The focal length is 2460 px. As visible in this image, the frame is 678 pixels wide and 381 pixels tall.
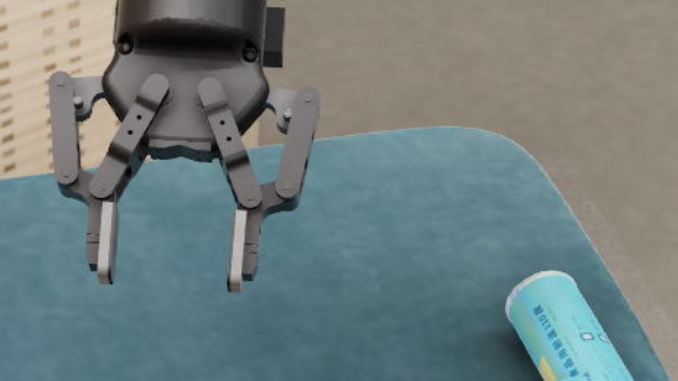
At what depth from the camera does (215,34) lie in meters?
1.226

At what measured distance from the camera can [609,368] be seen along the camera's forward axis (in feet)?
4.618

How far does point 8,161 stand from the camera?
194.1cm

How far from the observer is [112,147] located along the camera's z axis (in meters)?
1.223

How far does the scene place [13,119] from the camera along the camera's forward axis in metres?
1.922

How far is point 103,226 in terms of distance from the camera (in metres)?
1.216

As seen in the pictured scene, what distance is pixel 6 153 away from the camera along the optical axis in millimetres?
1935

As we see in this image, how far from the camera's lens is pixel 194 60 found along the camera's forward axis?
1.242 meters

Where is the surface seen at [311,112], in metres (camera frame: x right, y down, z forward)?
(-0.014, -0.039, 1.233)

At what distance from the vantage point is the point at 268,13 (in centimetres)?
131.8
